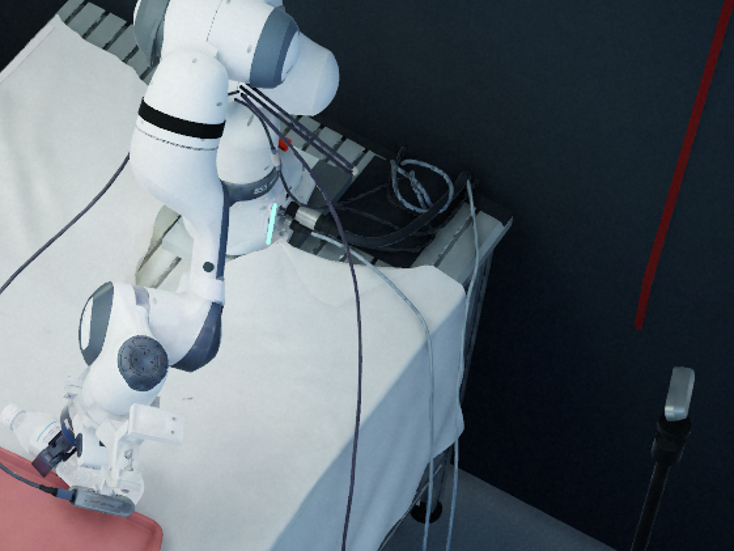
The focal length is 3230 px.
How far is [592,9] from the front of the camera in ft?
14.913

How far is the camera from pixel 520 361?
5148 millimetres

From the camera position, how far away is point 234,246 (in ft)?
15.458

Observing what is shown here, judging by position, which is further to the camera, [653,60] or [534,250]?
[534,250]

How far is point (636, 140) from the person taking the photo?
15.335 feet

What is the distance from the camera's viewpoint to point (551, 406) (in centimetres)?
518.1

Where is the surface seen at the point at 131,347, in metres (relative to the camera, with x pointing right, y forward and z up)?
(-0.300, 4.104, -0.092)

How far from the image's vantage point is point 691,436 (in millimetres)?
5050

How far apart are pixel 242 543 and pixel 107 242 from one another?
1.861 feet

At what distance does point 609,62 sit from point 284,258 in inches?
21.85

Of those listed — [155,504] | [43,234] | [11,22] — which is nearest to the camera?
[155,504]

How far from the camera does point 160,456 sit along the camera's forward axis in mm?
4514

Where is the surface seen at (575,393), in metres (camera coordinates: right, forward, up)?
(0.331, 5.128, -0.187)

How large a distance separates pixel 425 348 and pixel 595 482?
0.651 metres

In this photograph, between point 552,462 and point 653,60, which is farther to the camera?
point 552,462

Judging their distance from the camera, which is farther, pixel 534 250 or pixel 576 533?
pixel 576 533

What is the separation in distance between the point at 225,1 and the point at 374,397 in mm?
734

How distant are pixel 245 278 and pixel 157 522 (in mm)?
438

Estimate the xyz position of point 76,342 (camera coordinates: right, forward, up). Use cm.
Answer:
(-41.7, 462.8, -9.6)

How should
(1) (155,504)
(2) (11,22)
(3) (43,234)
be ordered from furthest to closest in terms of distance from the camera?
(2) (11,22) > (3) (43,234) > (1) (155,504)

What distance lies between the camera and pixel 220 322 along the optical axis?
421.6 centimetres

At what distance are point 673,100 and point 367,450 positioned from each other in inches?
26.36

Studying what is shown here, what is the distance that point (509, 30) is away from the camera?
4660 mm
